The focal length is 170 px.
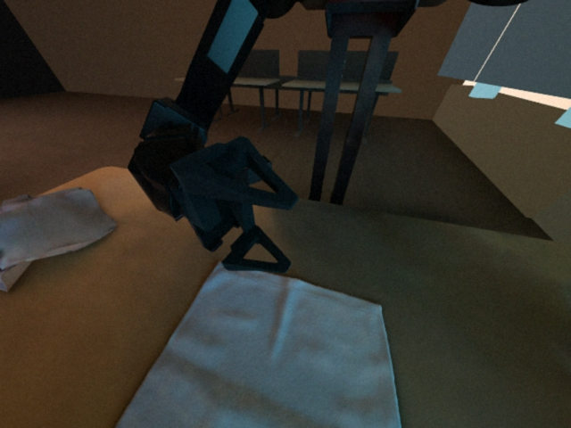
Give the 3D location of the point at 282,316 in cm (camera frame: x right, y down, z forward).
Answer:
(-0.5, 15.9, 26.9)

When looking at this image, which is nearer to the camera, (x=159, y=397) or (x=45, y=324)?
(x=159, y=397)

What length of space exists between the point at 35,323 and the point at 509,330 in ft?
2.377

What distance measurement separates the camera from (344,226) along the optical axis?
42.4 cm

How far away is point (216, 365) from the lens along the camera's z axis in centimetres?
22.8

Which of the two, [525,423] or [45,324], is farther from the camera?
[45,324]

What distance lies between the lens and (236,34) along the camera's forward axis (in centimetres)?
34.1

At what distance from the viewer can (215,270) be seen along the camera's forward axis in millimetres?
323

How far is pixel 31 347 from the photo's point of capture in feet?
0.792

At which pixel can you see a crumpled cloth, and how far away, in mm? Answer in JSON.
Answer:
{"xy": [21, 219], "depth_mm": 323}

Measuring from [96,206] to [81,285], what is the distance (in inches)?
9.35

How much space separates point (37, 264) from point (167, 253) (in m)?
0.237

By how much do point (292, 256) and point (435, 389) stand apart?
260 mm

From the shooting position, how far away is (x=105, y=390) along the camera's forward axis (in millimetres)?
211

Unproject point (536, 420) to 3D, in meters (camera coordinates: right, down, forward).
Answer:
(0.289, 0.238, 0.199)

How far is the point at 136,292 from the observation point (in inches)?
11.74

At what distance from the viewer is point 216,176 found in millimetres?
120

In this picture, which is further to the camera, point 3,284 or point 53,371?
point 3,284
